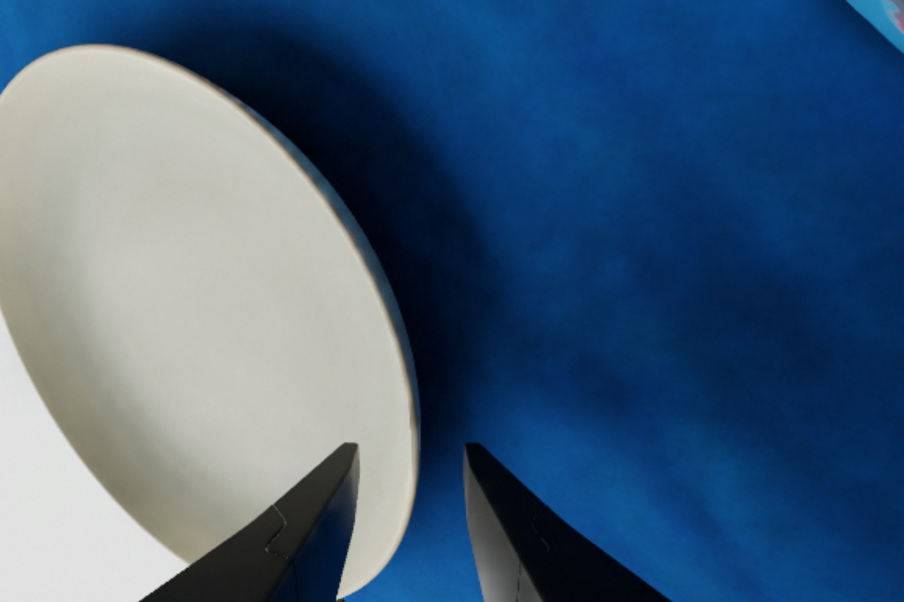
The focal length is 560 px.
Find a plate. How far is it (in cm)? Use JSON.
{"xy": [107, 227], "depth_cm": 22.3}
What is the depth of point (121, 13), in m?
0.184
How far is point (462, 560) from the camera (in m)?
0.193
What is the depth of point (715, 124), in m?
0.116
